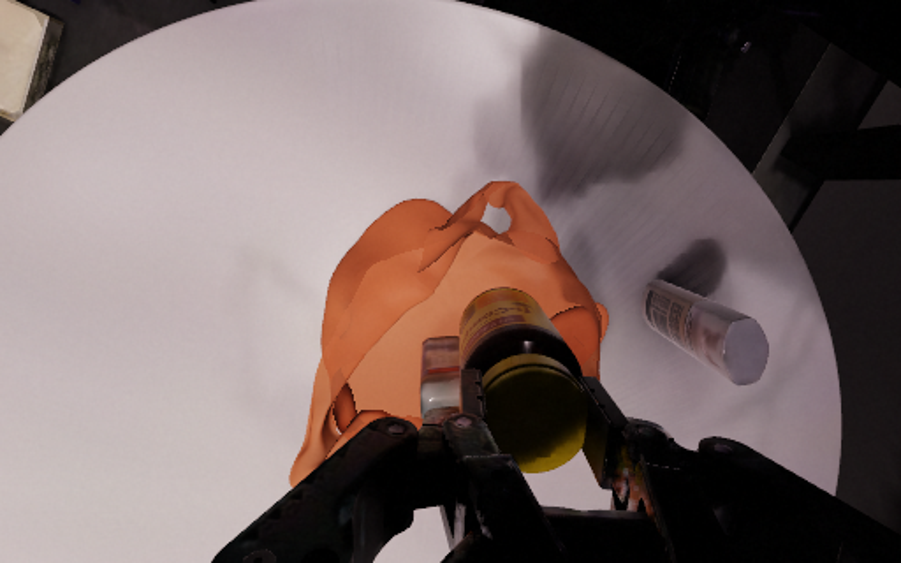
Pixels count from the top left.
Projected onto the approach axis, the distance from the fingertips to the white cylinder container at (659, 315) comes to 196 millimeters.
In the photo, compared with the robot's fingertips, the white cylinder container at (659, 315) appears higher.
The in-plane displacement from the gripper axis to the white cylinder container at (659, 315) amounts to 140 millimeters to the right and 24 millimeters down.
